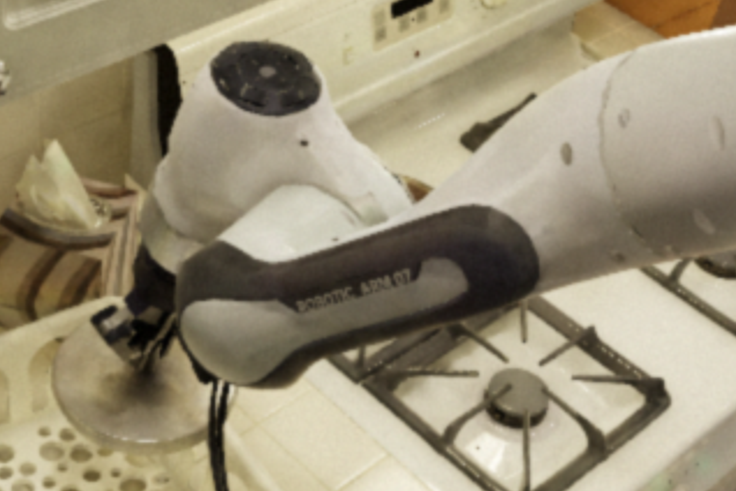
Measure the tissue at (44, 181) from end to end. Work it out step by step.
Real size ≈ 8.2 cm
Edges: (31, 155), (68, 229)
Apparent size = √((68 − 31)² + (229 − 155)²) = 83 px
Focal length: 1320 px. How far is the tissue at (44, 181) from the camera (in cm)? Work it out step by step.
Depth = focal length × real size ÷ apparent size = 1320 × 8.2 ÷ 83 = 130.4 cm
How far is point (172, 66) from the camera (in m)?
1.38
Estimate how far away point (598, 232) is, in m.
0.66
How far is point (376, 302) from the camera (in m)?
0.72
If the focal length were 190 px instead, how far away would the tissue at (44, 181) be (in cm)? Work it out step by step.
Depth = focal length × real size ÷ apparent size = 190 × 8.2 ÷ 83 = 18.8 cm
